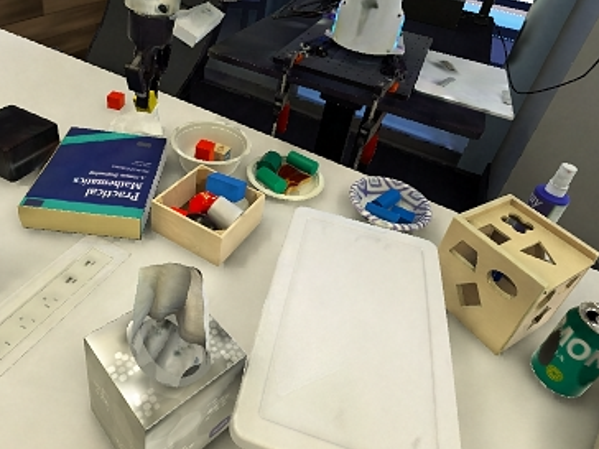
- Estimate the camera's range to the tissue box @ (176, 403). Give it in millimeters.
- 414 millimeters
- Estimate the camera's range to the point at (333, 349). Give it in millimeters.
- 503 millimeters
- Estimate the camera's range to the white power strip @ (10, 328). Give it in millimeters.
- 564 millimeters
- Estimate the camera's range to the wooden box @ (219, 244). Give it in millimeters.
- 681 millimeters
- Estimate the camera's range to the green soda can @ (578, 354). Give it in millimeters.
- 624 millimeters
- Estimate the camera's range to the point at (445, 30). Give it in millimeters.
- 1412 millimeters
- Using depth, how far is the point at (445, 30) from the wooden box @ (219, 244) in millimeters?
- 1117 millimeters
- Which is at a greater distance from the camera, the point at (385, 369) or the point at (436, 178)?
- the point at (436, 178)
